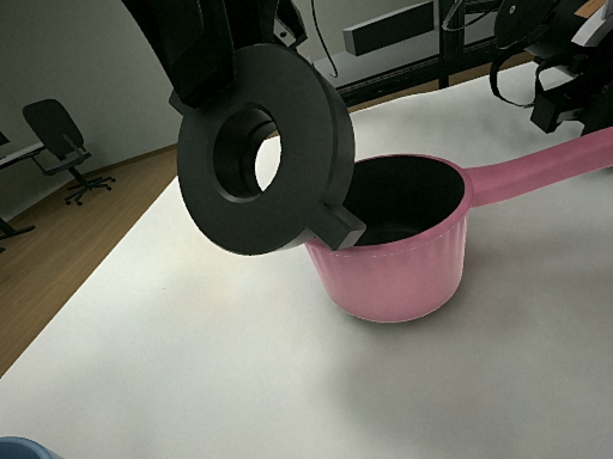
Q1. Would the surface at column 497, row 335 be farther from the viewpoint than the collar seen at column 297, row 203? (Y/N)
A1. Y.

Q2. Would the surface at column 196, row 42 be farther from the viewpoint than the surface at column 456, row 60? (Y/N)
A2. N.

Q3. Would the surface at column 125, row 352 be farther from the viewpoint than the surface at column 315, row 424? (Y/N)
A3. Y.

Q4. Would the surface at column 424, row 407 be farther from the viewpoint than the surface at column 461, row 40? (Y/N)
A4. N.

